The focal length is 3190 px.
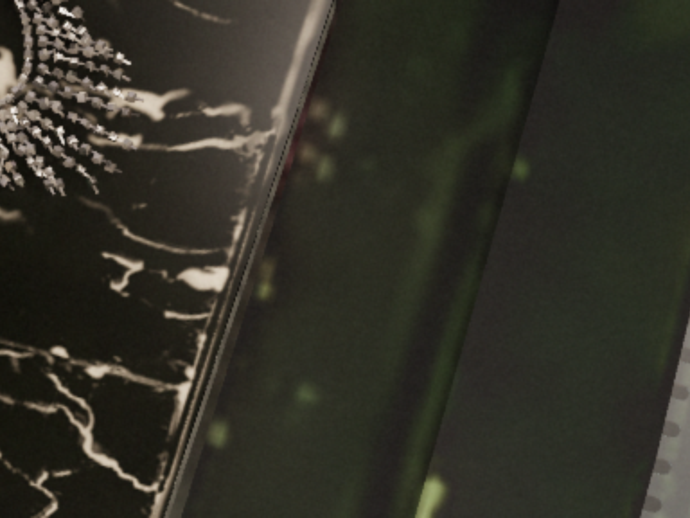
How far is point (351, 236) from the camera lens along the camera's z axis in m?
0.868

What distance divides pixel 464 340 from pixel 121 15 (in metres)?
0.137

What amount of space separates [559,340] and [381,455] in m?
0.057

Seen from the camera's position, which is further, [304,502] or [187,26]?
[187,26]

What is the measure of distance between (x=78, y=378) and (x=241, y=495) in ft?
0.180

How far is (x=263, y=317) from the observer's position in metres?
0.857

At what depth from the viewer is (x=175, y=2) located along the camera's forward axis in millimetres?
897

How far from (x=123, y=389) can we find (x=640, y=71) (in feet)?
0.560

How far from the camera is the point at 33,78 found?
886mm

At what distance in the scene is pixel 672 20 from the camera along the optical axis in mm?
894

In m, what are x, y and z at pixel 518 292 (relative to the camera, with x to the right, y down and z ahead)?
(0.047, 0.009, 0.858)

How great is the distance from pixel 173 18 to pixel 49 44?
36mm

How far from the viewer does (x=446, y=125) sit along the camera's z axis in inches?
34.76

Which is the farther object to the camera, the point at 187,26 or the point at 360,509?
the point at 187,26

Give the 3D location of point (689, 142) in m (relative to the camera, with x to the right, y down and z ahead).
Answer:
(0.095, -0.032, 0.878)

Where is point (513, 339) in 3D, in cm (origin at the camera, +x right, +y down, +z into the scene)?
(4.5, 2.1, 85.2)

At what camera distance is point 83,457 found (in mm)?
839

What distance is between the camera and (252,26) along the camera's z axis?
2.935 feet

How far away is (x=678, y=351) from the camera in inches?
33.55

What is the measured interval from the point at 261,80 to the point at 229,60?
0.036 feet
